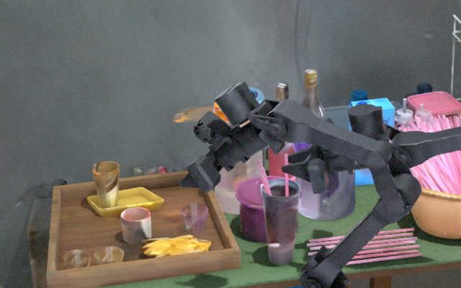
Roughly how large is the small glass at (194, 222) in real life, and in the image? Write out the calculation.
Real size ≈ 7.3 cm
Edge pixels: (194, 203), (194, 234)
Size in the image = 234 - 203 = 31 px
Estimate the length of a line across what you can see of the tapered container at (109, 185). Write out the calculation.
Real size ≈ 5.5 cm
Edge pixels: (95, 185), (118, 185)
Size in the image = 118 - 95 = 23 px
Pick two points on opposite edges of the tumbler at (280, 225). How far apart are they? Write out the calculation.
Real size ≈ 18.4 cm
Edge pixels: (280, 179), (280, 264)
Size in the image = 264 - 179 = 85 px
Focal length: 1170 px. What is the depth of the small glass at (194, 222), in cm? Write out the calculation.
Distance from the camera = focal length × real size / size in the image = 1170 × 7.3 / 31 = 275.5 cm
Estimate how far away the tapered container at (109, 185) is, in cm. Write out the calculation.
Distance from the camera = focal length × real size / size in the image = 1170 × 5.5 / 23 = 279.8 cm
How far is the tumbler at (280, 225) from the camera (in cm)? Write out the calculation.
Distance from the camera = focal length × real size / size in the image = 1170 × 18.4 / 85 = 253.3 cm
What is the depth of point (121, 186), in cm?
278.2
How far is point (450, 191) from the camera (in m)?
2.584
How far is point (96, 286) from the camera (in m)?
2.446
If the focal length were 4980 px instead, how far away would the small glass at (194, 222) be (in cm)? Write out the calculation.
Distance from the camera = focal length × real size / size in the image = 4980 × 7.3 / 31 = 1172.7 cm
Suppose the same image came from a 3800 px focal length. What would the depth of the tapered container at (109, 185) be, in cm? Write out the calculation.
Distance from the camera = focal length × real size / size in the image = 3800 × 5.5 / 23 = 908.7 cm
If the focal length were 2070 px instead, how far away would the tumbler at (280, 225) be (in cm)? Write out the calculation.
Distance from the camera = focal length × real size / size in the image = 2070 × 18.4 / 85 = 448.1 cm
